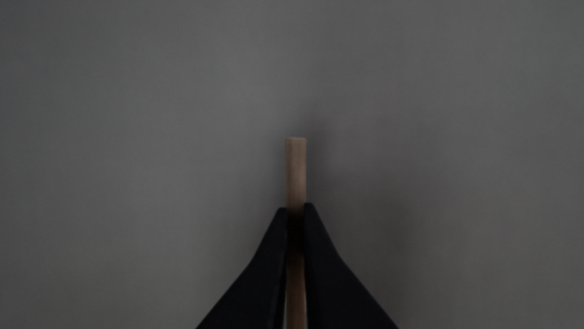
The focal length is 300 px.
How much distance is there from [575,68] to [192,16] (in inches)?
7.19

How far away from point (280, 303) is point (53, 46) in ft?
0.51

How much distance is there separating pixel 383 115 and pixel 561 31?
0.296ft

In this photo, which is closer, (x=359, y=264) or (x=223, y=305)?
(x=223, y=305)

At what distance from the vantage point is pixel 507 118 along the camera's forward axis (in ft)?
0.47

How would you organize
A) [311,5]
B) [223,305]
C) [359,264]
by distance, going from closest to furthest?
[223,305] < [311,5] < [359,264]

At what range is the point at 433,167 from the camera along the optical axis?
0.483 feet

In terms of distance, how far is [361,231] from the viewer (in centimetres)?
15.3

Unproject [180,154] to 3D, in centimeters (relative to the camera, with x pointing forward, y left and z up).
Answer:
(14.9, 5.5, 0.5)

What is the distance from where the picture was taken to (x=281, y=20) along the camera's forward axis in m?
0.14

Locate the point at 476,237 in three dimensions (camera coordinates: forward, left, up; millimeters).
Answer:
(153, -96, -38)

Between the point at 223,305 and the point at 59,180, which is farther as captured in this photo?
the point at 59,180

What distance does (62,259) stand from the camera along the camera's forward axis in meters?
0.16

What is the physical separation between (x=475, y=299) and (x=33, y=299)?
0.24m

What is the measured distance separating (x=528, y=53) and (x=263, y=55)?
12.6 centimetres

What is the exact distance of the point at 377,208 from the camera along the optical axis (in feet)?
0.50

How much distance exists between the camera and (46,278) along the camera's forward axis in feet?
0.53

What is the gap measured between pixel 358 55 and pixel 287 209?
8.1cm

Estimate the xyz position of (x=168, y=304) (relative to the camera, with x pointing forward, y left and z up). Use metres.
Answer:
(0.162, 0.066, -0.075)

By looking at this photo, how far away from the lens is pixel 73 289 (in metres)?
0.16

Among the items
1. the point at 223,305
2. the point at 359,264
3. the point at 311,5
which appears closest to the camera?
the point at 223,305

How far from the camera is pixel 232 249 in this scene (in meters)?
0.16
